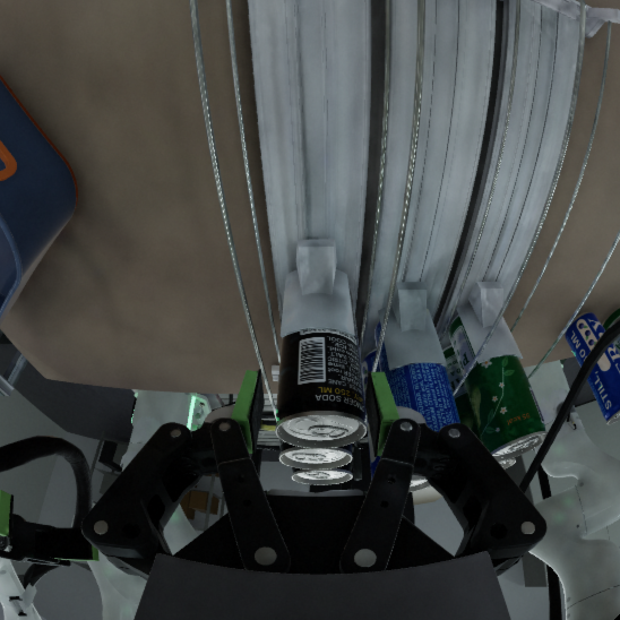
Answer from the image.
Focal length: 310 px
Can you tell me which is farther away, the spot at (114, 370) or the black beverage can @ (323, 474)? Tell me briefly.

the spot at (114, 370)

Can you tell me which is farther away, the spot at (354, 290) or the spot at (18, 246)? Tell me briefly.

the spot at (354, 290)

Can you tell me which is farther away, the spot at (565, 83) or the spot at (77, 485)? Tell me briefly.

the spot at (77, 485)

